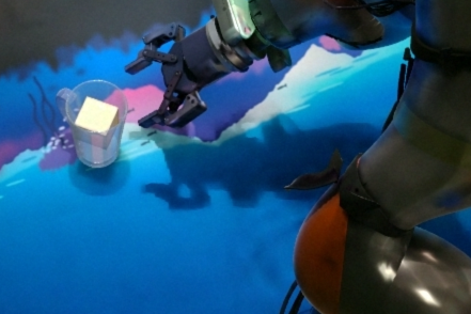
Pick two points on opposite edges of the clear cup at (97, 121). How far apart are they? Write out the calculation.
Physical size ~ 8.7 cm
Edge pixels: (71, 132), (126, 110)
Size in pixels = sqrt((126 - 71)**2 + (132 - 110)**2) = 59 px
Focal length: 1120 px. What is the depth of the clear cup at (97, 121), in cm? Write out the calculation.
Distance = focal length * physical size / size in pixels = 1120 * 8.7 / 59 = 165.2 cm
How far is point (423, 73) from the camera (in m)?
1.119
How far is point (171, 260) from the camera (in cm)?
165.2
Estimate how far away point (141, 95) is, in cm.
179.0
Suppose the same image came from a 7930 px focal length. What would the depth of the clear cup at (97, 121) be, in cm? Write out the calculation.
Distance = focal length * physical size / size in pixels = 7930 * 8.7 / 59 = 1169.3 cm
